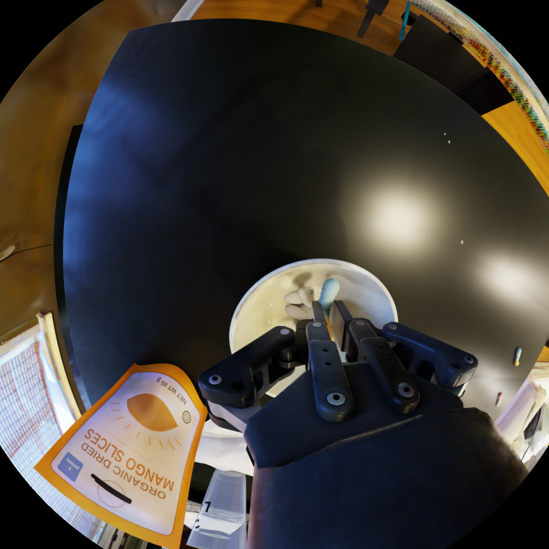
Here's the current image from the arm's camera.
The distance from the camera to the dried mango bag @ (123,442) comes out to 12.8 cm.
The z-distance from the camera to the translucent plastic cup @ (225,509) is 19.7 cm.
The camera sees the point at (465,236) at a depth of 17.9 cm.
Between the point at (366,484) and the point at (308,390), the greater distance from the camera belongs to the point at (308,390).
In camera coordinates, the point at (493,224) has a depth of 17.2 cm.
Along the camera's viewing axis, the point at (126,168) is 17.2 cm out.
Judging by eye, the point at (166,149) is 16.8 cm from the camera.
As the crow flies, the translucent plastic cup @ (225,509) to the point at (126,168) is 47.2 cm.
